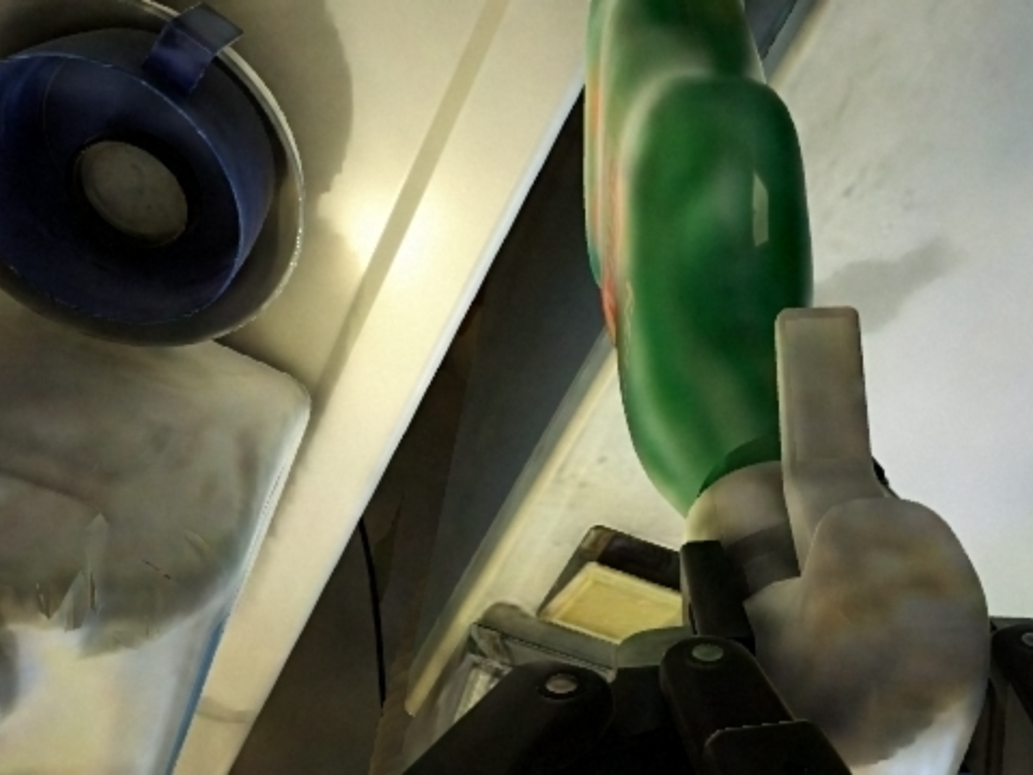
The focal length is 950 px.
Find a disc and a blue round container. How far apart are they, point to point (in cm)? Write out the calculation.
Disc: at (100, 175), depth ~ 38.7 cm
Blue round container: at (35, 216), depth ~ 38.1 cm
Gap across the image ~ 2.9 cm
Depth gap = 38.7 - 38.1 = 0.6 cm
Distance = sqrt(gap across the image**2 + depth gap**2) = sqrt(2.9**2 + 0.6**2) = 3.0 cm
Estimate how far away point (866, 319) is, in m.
0.550
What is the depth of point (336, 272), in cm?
43.7
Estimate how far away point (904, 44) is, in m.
0.464
